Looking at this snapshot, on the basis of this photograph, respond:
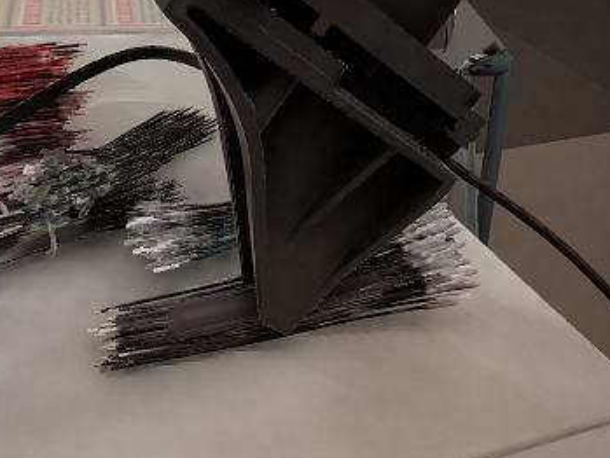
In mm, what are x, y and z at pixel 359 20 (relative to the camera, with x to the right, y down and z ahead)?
(14, -54, 260)

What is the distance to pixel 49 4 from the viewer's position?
0.681 metres

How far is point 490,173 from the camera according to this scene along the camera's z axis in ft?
5.624

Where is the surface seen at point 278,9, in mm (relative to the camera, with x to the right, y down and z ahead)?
(-7, -65, 296)

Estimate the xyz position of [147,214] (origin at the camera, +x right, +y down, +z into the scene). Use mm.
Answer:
(-60, -5, 379)

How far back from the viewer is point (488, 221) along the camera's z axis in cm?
176.0

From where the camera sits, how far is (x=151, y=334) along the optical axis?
32.4 centimetres

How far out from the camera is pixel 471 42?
1652 mm

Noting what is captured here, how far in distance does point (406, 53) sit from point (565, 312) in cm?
152.1

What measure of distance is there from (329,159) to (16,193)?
14.7 cm

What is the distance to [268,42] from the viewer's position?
0.259 m

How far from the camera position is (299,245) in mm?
311

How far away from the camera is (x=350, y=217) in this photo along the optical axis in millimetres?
311

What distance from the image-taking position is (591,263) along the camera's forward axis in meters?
1.863

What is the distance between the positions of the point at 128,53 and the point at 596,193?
1852 mm
